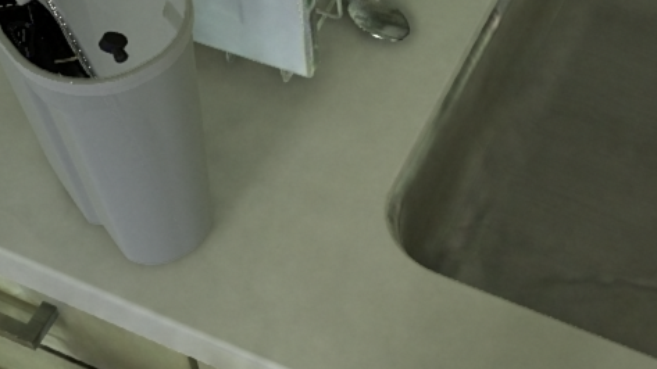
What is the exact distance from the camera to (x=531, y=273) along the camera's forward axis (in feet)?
3.238

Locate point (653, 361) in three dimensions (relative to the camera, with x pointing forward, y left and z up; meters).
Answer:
(0.795, -0.194, -0.106)

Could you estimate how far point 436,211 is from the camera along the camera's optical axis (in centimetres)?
98.5

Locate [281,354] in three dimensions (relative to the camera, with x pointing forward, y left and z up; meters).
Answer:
(0.810, 0.028, -0.102)

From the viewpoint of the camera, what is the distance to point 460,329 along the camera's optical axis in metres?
0.813

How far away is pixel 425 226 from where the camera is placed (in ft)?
3.190

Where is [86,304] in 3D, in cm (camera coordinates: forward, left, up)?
(86.4, 15.4, -7.7)

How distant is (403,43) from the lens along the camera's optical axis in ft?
3.084

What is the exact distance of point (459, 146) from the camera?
98.8cm

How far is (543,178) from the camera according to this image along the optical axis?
103.4 cm

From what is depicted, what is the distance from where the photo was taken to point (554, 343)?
2.640ft

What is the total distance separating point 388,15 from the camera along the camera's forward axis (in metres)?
0.951

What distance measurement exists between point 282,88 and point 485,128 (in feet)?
0.624
